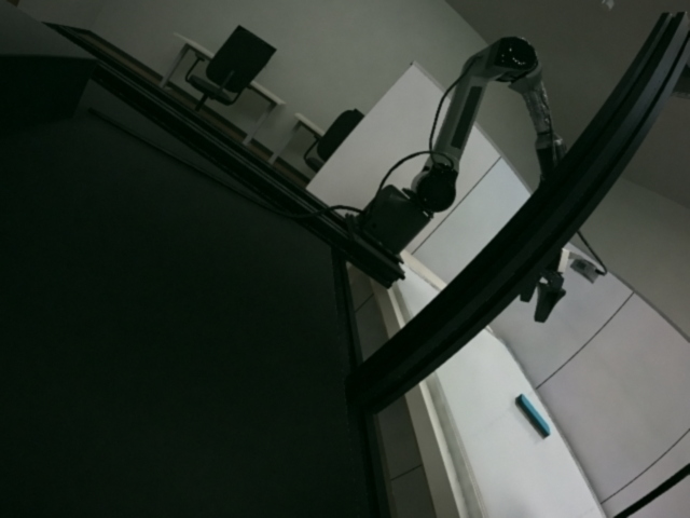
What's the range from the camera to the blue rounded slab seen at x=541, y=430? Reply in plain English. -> Approximately 0.461 m.
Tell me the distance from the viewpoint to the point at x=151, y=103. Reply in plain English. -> Estimated at 0.341 m.
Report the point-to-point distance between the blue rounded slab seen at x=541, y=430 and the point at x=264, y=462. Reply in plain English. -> Approximately 0.589 m.
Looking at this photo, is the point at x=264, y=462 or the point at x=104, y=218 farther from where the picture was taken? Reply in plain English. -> That would be the point at x=104, y=218.
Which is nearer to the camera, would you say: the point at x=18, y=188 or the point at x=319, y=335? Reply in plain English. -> The point at x=18, y=188 is nearer the lens.
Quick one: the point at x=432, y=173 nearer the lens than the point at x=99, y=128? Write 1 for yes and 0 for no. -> 0
